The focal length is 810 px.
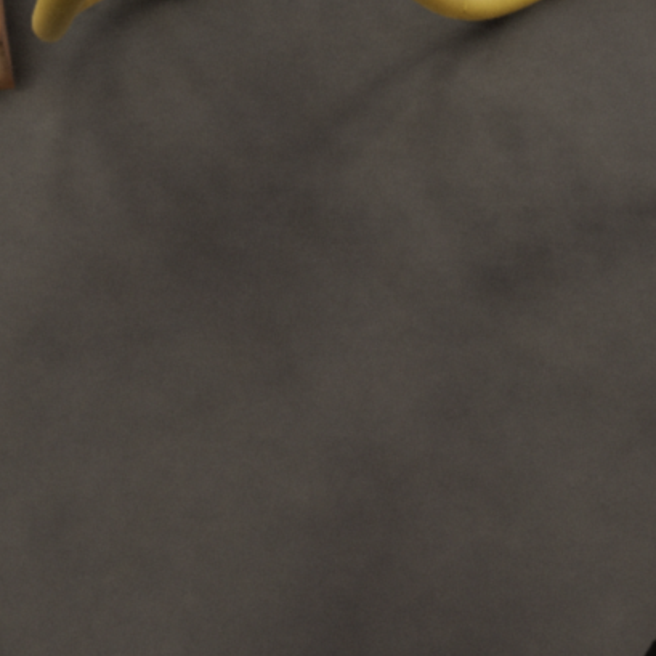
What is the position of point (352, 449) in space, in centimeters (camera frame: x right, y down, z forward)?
(0.4, 2.1, 13.5)

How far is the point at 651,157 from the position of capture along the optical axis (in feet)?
0.636

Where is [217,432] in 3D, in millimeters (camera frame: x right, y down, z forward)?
(-19, 18, 136)

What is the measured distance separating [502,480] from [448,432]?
0.041ft

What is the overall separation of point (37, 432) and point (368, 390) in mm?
57

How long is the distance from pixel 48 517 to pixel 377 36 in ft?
0.506

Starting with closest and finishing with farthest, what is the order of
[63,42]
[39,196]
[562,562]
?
1. [562,562]
2. [39,196]
3. [63,42]

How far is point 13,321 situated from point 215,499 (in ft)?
0.177

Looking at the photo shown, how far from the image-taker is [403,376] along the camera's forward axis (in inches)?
5.77

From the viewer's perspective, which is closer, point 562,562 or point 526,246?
point 562,562

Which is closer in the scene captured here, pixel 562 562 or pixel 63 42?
pixel 562 562

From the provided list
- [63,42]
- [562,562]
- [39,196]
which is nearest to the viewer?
[562,562]

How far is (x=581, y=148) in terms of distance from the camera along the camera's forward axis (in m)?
0.195

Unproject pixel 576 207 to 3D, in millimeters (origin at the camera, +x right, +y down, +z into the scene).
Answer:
(54, -25, 181)

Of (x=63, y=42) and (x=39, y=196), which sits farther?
(x=63, y=42)

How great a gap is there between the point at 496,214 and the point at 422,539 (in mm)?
80

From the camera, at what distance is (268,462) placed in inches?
5.22

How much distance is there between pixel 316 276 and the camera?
16.2cm

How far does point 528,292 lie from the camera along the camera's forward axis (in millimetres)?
163

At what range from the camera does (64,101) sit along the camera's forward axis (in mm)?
193

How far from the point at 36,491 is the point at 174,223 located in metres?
0.066

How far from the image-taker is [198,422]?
0.137 m

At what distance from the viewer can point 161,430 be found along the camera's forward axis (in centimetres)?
13.5
